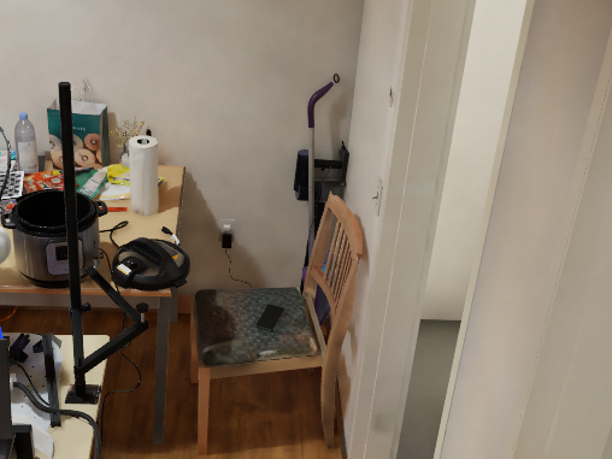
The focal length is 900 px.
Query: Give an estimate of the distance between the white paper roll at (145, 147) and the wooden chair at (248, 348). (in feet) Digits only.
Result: 2.7
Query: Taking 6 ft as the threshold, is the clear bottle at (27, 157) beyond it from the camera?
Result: yes
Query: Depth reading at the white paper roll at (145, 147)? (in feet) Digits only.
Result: 10.6
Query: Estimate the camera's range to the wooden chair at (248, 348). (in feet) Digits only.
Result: 10.6
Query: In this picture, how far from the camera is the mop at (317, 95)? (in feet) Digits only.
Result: 11.7
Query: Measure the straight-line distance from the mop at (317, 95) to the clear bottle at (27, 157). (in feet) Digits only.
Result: 3.8
